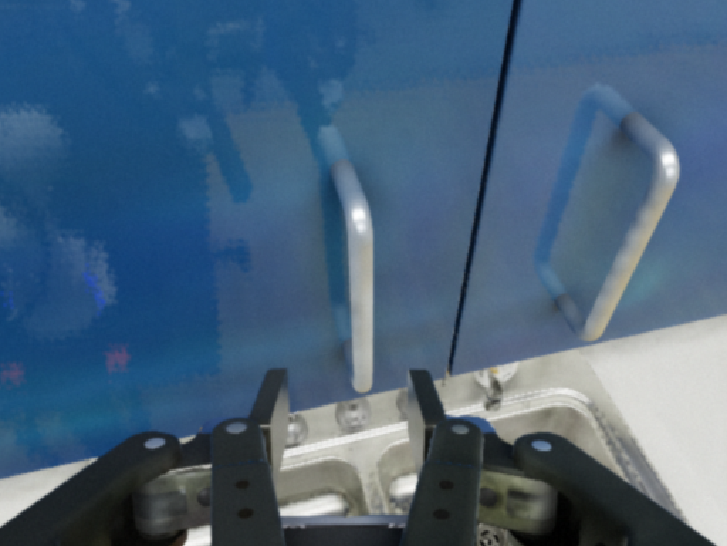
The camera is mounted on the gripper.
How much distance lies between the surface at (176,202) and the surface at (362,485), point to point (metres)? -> 0.752 m
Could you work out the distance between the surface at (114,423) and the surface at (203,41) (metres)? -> 0.188 m
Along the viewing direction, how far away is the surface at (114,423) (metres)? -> 0.263 m
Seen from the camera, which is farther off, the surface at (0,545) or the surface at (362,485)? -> the surface at (362,485)
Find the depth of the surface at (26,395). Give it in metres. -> 0.234 m
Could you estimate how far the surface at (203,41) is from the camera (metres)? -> 0.149 m
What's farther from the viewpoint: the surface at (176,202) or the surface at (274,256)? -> the surface at (274,256)
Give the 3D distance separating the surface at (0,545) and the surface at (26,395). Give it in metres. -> 0.155 m
